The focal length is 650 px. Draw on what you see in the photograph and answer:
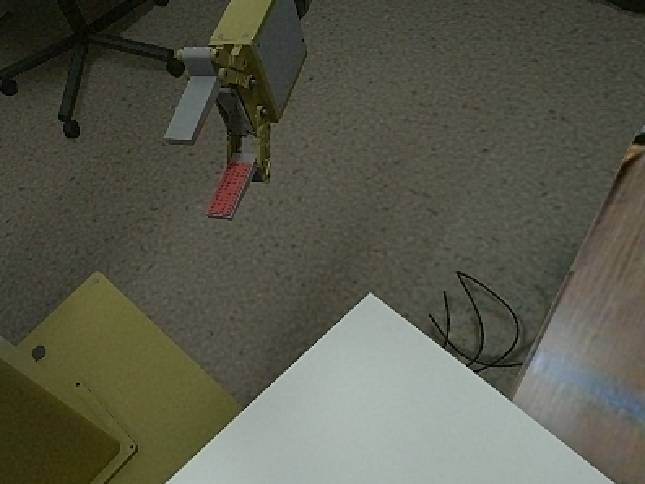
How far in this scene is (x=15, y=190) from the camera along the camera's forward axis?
5.763 ft

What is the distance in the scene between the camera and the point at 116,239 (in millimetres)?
1614

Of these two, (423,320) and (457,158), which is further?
(457,158)

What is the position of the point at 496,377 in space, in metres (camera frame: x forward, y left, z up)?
(1.321, -0.322, -0.257)

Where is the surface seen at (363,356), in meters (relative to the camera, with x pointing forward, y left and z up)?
(0.438, -0.024, -0.075)

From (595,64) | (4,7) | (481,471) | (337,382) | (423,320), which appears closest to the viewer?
(481,471)

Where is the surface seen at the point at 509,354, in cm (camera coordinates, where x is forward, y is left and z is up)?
(134.1, -35.1, -21.7)

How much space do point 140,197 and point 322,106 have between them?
548 mm

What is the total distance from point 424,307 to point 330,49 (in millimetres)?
844

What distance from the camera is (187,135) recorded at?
0.454m

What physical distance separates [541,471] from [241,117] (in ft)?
1.089

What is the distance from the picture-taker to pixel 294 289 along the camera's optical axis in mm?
1473

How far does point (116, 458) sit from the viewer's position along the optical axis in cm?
101.6

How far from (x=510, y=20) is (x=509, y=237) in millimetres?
683

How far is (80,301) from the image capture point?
119.5cm

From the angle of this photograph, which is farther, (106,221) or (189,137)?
(106,221)

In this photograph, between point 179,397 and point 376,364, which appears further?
point 179,397

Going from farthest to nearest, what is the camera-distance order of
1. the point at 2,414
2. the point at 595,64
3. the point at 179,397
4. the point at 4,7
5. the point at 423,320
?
the point at 595,64 > the point at 4,7 > the point at 423,320 > the point at 179,397 > the point at 2,414

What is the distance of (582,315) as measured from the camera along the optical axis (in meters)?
0.449

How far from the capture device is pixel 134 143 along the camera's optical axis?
5.855 ft

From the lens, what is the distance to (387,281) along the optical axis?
1.455m

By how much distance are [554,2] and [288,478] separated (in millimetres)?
1741

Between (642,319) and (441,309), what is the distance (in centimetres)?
96.9
